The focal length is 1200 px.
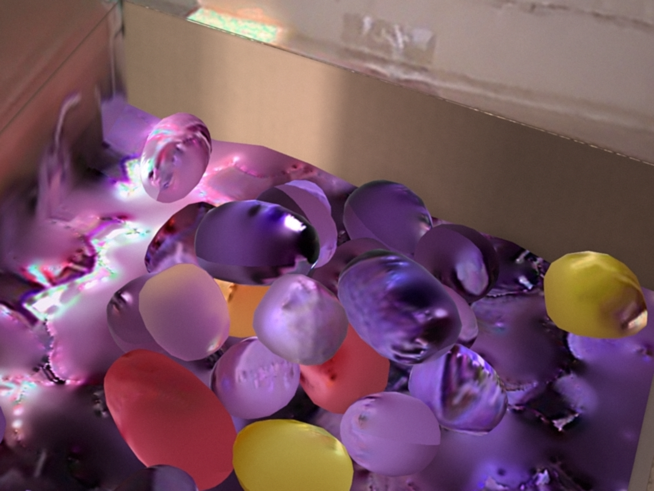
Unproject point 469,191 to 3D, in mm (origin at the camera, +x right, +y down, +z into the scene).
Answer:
(69, -26, 581)

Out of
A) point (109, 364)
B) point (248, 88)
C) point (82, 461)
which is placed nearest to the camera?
point (82, 461)

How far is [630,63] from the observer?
0.543 metres

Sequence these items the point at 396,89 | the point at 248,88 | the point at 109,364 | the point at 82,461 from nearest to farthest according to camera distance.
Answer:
the point at 82,461
the point at 109,364
the point at 396,89
the point at 248,88

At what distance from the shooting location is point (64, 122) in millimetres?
576

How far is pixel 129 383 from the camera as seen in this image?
1.550 feet

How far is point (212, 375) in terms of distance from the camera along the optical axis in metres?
0.491

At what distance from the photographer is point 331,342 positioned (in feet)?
1.534

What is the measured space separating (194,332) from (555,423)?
0.156 meters

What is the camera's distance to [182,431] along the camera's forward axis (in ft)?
1.495

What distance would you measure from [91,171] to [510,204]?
213 millimetres

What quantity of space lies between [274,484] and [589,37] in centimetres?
25.1

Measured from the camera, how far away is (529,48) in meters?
0.553

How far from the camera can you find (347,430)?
18.53 inches

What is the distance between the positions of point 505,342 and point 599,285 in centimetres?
5.1

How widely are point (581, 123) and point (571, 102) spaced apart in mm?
11

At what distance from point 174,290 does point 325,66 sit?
0.153m

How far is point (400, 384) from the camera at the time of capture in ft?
1.709

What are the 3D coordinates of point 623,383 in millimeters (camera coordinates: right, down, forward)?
(130, 61, 529)

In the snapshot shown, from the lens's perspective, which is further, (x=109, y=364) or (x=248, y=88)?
(x=248, y=88)

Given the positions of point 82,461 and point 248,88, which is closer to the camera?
point 82,461

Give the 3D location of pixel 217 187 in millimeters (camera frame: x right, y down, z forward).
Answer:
(-55, -29, 605)
